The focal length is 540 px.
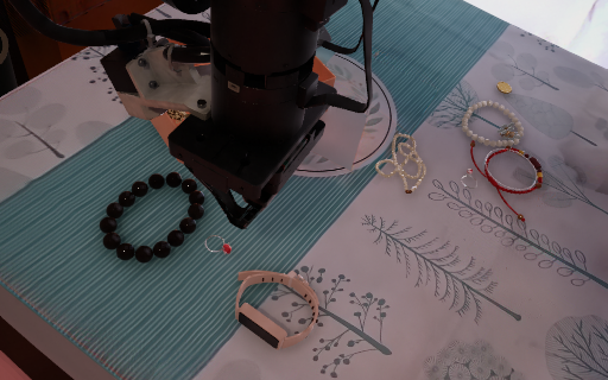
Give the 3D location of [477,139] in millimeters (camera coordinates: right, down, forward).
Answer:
(202, -58, 629)

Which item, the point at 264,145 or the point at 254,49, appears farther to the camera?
the point at 264,145

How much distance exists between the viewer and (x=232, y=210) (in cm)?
38.9

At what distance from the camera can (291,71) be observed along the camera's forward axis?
282 millimetres

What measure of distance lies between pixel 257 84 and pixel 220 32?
3.3 cm

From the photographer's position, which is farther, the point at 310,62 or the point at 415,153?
the point at 415,153

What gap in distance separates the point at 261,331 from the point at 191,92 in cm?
20.6

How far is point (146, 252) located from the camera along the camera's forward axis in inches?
18.36

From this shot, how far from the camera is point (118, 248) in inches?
18.35

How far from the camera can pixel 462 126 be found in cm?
64.0

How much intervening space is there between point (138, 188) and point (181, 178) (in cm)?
4.1

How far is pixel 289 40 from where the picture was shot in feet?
0.859

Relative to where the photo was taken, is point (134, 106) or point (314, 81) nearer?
point (314, 81)

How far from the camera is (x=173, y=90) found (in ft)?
1.134

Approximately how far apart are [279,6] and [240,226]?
194 mm

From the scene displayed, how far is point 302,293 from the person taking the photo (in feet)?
1.563

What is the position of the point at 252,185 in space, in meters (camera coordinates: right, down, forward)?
(-0.029, -0.002, 0.301)
